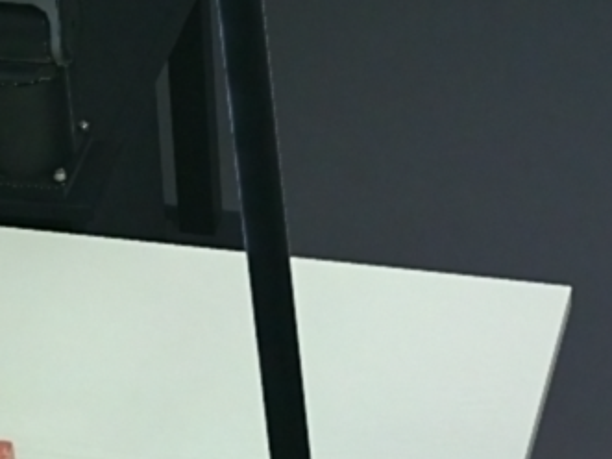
In the comparison between the spot at pixel (348, 458) and the spot at pixel (337, 189), the closer to the camera is the spot at pixel (348, 458).
Between the spot at pixel (357, 389) and the spot at pixel (87, 73), the one that lies farther from the camera is the spot at pixel (87, 73).
Looking through the camera, the spot at pixel (378, 456) is about 2.16 m away.
In camera coordinates, the spot at pixel (61, 245) has a depth of 2.39 m.
As the crow flies, the spot at pixel (378, 456) to the spot at pixel (357, 389) is 0.08 m.
